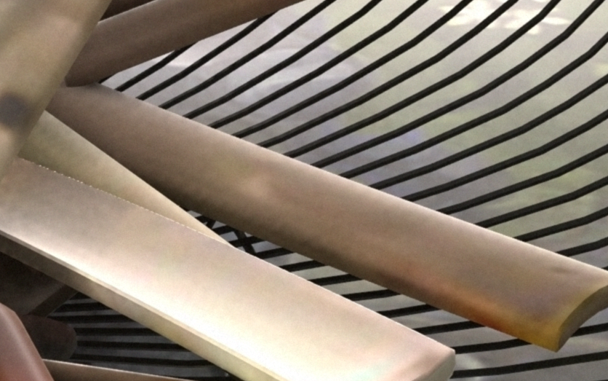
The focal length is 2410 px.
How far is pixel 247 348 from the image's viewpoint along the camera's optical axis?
16.05 inches

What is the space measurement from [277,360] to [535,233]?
0.125 meters

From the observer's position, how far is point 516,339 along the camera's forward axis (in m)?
0.480

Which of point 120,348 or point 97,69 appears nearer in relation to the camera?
point 120,348

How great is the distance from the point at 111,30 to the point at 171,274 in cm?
13.5

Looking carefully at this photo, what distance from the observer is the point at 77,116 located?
1.821ft

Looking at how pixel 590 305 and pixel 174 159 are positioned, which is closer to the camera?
pixel 590 305

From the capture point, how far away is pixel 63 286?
503 mm

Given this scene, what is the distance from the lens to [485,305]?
469mm

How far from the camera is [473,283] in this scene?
47.4cm

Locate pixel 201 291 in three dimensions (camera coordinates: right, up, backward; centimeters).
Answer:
(-1.9, -1.8, -44.1)

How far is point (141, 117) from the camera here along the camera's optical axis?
0.551 meters

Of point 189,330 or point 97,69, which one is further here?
point 97,69

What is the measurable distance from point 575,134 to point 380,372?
15.7 cm

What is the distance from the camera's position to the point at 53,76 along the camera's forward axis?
0.490 m

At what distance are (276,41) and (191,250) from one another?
15.8 cm

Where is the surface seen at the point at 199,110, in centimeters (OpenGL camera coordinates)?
(-2.5, 1.9, -58.6)
